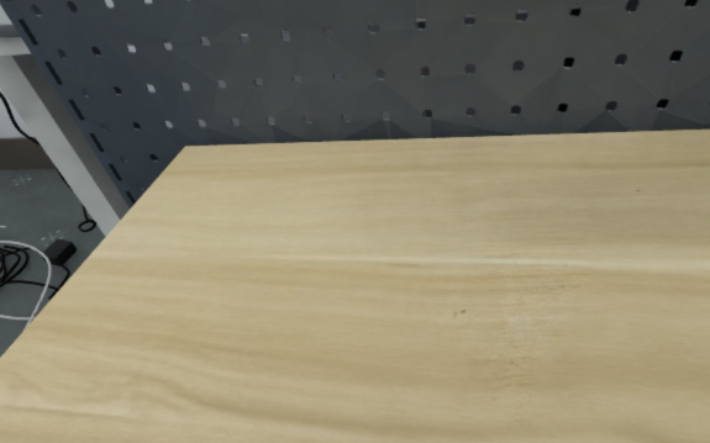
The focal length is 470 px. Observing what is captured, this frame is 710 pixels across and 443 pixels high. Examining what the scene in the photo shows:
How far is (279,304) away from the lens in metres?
0.196

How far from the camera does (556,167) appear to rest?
0.237m

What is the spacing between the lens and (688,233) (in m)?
0.185

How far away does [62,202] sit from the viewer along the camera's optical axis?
5.264 ft

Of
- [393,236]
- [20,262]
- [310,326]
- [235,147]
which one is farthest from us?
[20,262]

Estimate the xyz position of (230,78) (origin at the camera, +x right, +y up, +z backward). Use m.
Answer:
(-0.074, 0.085, -0.296)

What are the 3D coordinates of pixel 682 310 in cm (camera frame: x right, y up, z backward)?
(11.7, -3.2, -15.8)

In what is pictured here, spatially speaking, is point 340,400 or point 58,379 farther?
point 58,379

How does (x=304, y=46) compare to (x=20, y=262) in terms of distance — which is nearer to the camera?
(x=304, y=46)

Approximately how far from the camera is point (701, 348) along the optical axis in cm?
14.5

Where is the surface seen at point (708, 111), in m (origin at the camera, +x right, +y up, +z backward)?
(0.187, 0.057, -0.240)

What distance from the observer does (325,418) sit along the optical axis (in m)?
0.151

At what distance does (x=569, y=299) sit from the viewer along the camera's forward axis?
17.0cm

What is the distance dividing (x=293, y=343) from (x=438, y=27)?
17.6cm

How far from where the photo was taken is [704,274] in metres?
0.168

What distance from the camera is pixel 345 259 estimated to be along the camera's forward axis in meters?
0.210

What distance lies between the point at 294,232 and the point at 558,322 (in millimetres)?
128

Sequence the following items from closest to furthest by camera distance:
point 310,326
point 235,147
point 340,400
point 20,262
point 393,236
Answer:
point 340,400 < point 310,326 < point 393,236 < point 235,147 < point 20,262

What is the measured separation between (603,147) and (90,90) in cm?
31.8

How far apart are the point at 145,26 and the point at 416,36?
0.516 feet

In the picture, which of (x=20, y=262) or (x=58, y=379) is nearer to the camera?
(x=58, y=379)

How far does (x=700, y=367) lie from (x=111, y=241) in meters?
0.265

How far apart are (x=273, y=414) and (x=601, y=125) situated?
22.8cm
